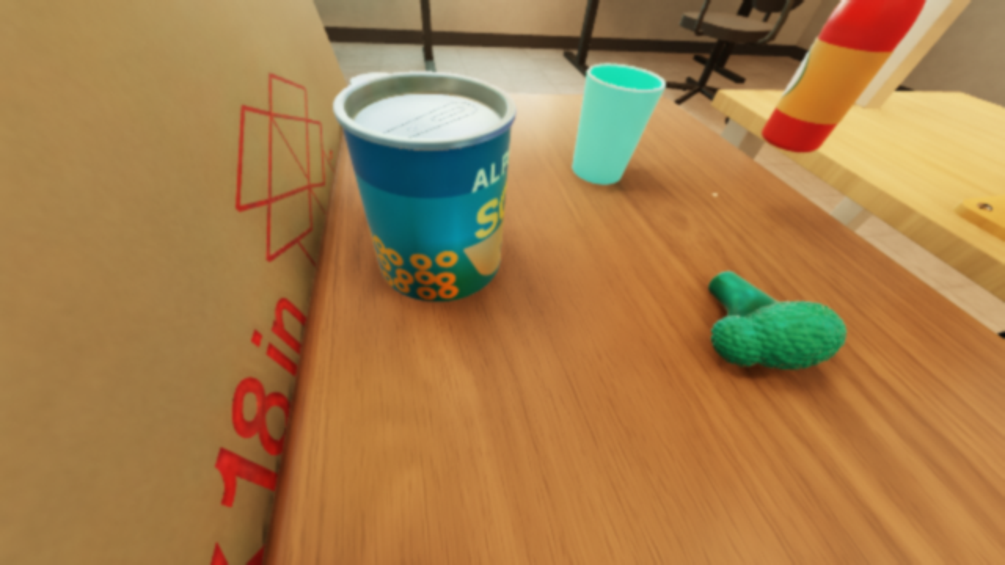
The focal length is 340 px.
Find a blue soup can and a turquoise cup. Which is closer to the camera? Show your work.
Blue soup can: at (459, 212), depth: about 12.8 cm
Turquoise cup: at (600, 137), depth: about 22.0 cm
Compare the depths: 12.8 < 22.0
Answer: blue soup can
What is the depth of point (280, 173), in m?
0.170
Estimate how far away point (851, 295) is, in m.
0.188
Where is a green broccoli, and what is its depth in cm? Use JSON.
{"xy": [784, 330], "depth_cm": 13.4}
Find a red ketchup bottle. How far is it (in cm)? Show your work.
Position in the image: (839, 60)
Edges: (810, 47), (868, 85)
Apparent size = sqrt((868 - 810)^2 + (85 - 47)^2) = 69 px
True size: about 3.4 cm
Depth = focal length * true size / apparent size = 340 * 3.4 / 69 = 16.8 cm
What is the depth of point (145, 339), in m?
0.084
